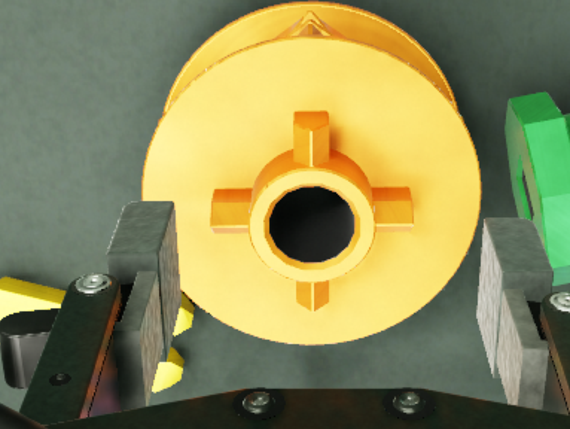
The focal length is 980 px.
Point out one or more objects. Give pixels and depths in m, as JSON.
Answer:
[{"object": "orange spool", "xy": [273, 236], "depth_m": 0.171}]

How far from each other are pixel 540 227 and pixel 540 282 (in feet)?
0.140

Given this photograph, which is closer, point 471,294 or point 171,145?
point 171,145

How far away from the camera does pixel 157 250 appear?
5.51 inches

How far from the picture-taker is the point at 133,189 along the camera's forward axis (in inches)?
8.50

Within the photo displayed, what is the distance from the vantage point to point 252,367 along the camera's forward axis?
0.773 feet

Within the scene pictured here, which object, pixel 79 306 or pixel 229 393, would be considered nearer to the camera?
pixel 229 393

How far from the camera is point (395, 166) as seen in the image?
17.4cm

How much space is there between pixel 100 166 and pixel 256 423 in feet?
0.402

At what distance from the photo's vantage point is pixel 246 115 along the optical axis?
0.170 meters

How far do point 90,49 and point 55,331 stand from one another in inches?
3.73

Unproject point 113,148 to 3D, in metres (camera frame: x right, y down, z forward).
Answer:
(-0.037, -0.014, 0.212)

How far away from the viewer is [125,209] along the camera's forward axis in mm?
152

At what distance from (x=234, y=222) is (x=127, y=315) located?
0.043 metres

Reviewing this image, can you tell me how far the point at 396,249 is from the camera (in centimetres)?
18.1

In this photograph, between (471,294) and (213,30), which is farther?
(471,294)

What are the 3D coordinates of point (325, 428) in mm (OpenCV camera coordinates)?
(4, 22, 100)

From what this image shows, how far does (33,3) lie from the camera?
198 mm
